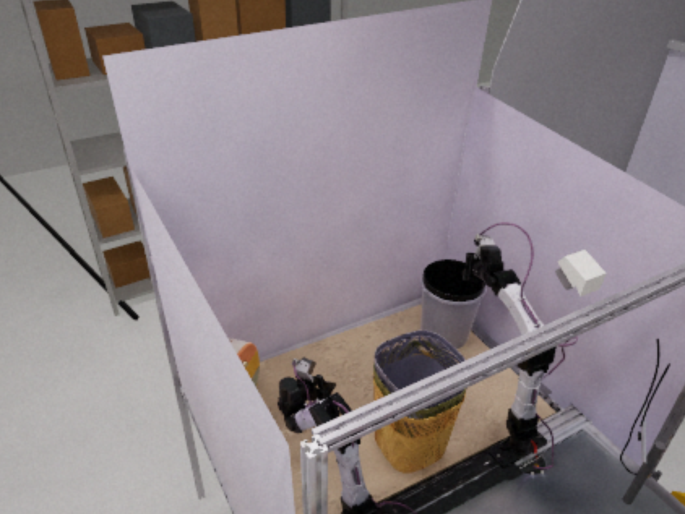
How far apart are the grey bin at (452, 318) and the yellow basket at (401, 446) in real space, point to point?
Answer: Approx. 0.59 m.
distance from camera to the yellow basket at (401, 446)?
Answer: Approx. 1.68 m.
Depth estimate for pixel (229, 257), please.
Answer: Approx. 1.85 m.
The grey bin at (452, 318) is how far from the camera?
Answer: Approx. 2.10 m.
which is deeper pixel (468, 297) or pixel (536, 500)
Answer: Pixel (468, 297).
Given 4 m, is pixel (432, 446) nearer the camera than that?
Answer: Yes.
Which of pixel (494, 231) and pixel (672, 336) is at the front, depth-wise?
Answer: Pixel (672, 336).
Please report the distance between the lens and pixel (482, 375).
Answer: Approx. 0.92 m.
